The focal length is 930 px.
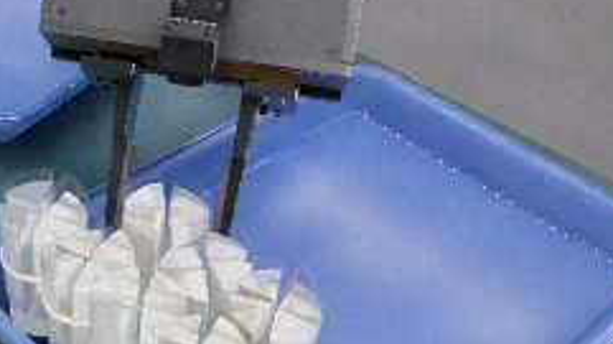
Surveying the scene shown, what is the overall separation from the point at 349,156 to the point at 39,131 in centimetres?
20.1

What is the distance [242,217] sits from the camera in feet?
1.787

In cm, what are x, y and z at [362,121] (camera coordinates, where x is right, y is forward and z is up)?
(3.7, 64.3, 3.4)

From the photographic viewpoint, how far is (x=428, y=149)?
2.045ft

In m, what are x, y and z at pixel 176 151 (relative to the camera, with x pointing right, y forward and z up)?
(-0.076, 0.536, 0.012)

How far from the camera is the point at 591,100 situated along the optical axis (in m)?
2.181

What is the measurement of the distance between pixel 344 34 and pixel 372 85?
0.201m

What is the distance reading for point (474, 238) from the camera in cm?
56.3

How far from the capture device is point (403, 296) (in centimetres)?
51.4

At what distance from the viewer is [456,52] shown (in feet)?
7.446

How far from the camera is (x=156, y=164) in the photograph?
524 millimetres

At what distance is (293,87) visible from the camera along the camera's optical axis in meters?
0.441

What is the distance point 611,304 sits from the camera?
535 millimetres

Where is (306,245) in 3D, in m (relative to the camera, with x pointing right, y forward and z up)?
(0.000, 0.534, -0.042)

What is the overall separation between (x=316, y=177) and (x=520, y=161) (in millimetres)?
125

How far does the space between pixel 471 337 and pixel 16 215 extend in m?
0.245
